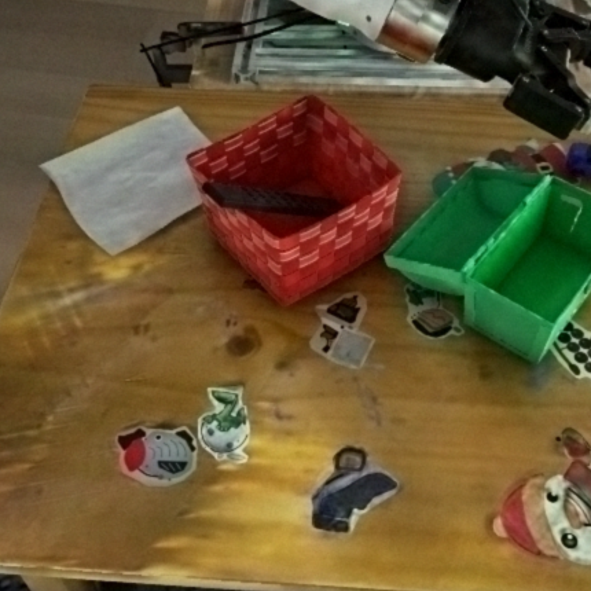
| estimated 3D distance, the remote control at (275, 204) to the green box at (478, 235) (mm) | 186 |
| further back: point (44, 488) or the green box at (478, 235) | green box at (478, 235) |
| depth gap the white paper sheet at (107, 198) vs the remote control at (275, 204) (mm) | 112 |
